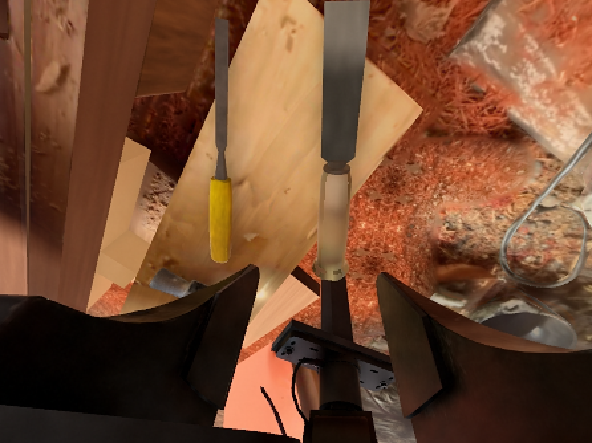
**Between the wide wooden handled chisel at (335,190) and the surface at (535,122), how far is it? Answer in m.**
0.406 metres.

**camera to the yellow handled chisel at (217,189) distance pls
Answer in m.**
0.237 metres.

**Find the depth of the wide wooden handled chisel at (335,190). Answer in m.**
0.212 metres.

